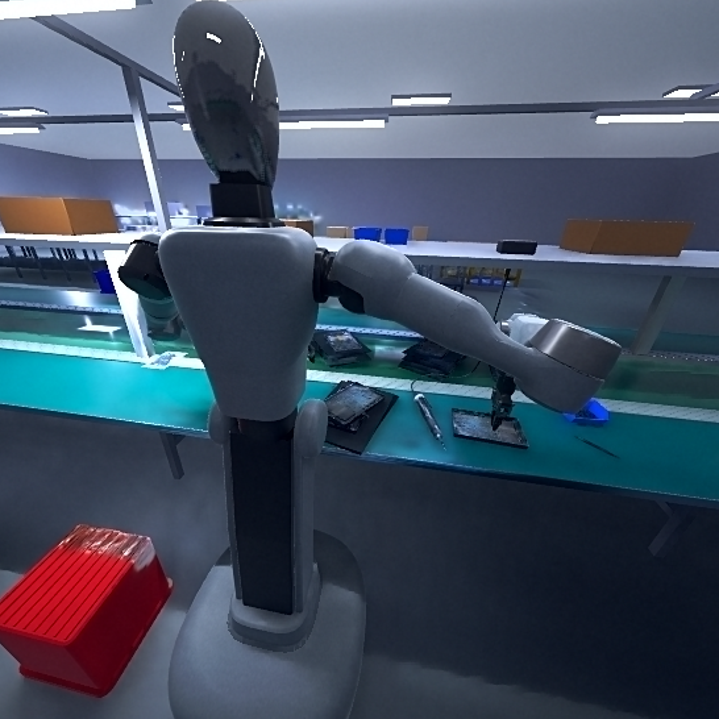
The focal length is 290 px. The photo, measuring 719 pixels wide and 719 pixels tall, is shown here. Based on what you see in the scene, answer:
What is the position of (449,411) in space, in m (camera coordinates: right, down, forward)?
(0.312, 0.178, 1.054)

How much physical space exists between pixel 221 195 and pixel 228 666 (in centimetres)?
115.6

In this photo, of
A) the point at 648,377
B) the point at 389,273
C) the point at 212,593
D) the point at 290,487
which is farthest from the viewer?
the point at 648,377

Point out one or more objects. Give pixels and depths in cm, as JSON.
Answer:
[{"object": "foam mat", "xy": [349, 440], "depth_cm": 87.9}]

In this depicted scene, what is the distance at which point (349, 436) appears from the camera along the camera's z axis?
894 millimetres

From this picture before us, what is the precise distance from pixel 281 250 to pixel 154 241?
1.026 ft

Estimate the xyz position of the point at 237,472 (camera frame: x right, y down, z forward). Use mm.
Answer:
(-300, 271, 712)

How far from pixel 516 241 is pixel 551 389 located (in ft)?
2.898

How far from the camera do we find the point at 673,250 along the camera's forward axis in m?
1.141

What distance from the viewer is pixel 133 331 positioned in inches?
49.10

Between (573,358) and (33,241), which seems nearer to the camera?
(573,358)

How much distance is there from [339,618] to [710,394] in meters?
1.691

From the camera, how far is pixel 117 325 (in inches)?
67.92

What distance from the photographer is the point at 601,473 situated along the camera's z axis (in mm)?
833

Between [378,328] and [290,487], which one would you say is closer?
[290,487]

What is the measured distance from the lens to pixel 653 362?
1.544 meters

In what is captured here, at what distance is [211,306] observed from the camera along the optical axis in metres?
0.477

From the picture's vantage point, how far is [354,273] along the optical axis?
0.484 metres
